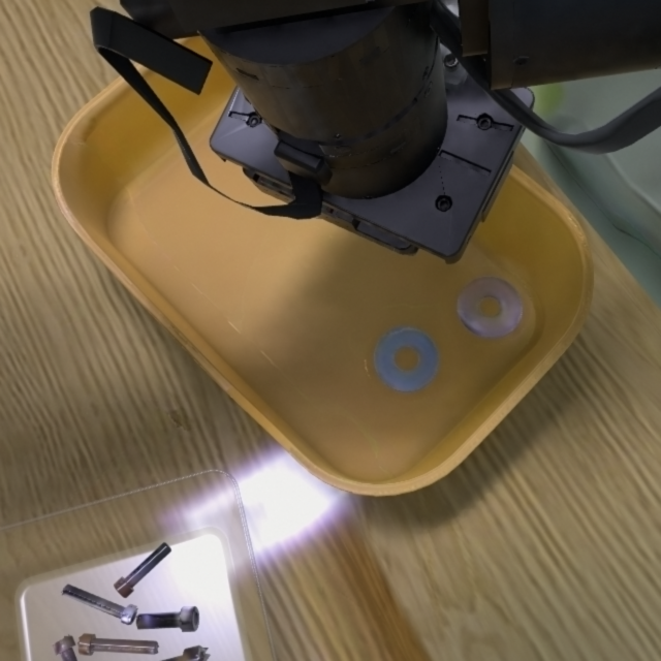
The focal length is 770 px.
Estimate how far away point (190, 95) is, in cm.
41.2
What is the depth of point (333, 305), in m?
0.390
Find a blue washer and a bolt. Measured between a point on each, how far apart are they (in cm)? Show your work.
Blue washer: at (420, 377), depth ≈ 37.2 cm
Bolt: at (111, 608), depth ≈ 34.1 cm
Gap across the image ≈ 17.4 cm
Depth gap = 37.2 - 34.1 = 3.1 cm
Total distance = √(gap across the image² + depth gap²) = √(17.4² + 3.1²) = 17.7 cm
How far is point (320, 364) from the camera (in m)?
0.380
